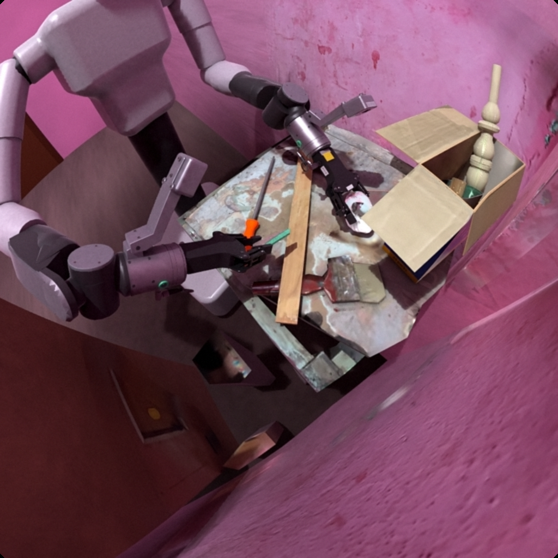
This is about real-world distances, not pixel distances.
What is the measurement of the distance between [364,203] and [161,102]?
53.4 centimetres

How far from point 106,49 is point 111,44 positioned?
1.4 cm

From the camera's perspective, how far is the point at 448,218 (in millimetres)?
279

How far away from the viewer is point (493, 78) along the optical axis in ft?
0.836

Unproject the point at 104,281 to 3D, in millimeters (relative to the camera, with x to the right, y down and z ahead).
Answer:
(-194, 3, 257)

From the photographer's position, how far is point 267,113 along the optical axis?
46.2 cm

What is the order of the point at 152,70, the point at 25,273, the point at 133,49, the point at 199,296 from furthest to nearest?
the point at 199,296
the point at 152,70
the point at 133,49
the point at 25,273

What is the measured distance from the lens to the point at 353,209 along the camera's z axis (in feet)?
1.584

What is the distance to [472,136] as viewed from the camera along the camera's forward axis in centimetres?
32.3

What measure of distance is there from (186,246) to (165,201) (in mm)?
90

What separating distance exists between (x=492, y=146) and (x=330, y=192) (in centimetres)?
32.1

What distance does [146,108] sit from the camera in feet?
1.627

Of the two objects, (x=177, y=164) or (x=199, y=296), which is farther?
(x=199, y=296)

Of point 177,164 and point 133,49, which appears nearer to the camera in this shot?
point 177,164

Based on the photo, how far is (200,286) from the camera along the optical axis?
41.44 inches

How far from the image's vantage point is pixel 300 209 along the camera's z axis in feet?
1.785

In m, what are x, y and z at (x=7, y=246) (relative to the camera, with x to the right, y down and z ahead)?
(-0.417, -0.050, 0.261)
